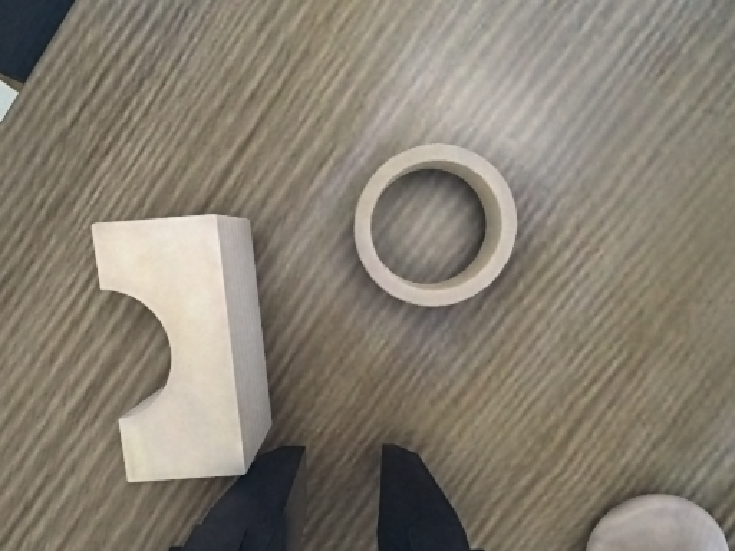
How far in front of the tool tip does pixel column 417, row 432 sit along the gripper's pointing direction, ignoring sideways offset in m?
0.011 m.
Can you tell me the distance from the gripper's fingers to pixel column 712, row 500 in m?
0.113 m.
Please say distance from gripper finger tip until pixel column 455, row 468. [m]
0.035 m.
